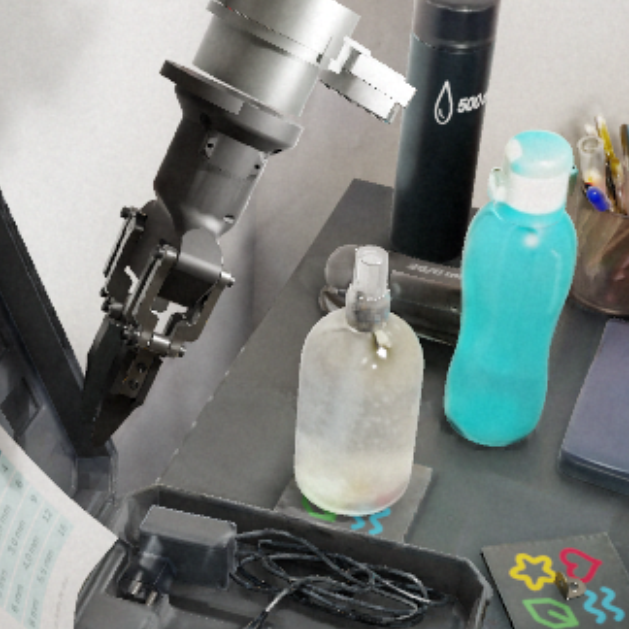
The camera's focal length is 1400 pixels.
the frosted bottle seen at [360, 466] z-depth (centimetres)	86.1
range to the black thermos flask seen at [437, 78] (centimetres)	104.0
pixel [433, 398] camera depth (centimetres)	99.8
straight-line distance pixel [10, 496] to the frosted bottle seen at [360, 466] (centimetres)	21.3
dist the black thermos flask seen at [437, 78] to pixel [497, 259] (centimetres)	22.2
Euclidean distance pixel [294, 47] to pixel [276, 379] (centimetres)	34.5
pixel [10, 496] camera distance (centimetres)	77.0
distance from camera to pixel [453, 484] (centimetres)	92.8
